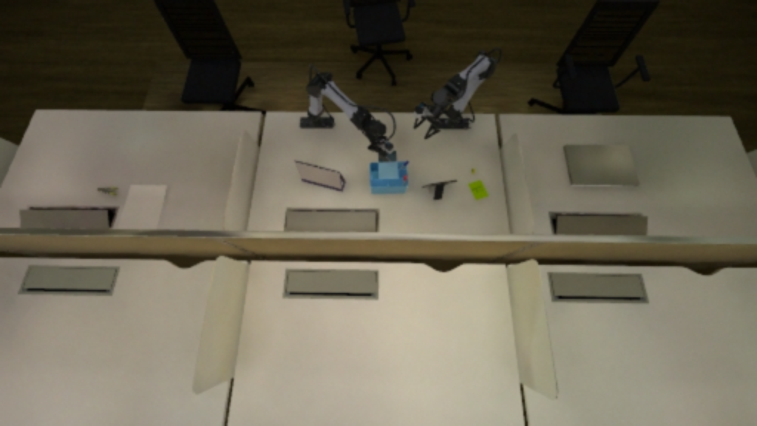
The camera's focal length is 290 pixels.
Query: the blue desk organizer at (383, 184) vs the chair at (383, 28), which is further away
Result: the chair
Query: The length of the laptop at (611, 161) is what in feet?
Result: 1.2 feet
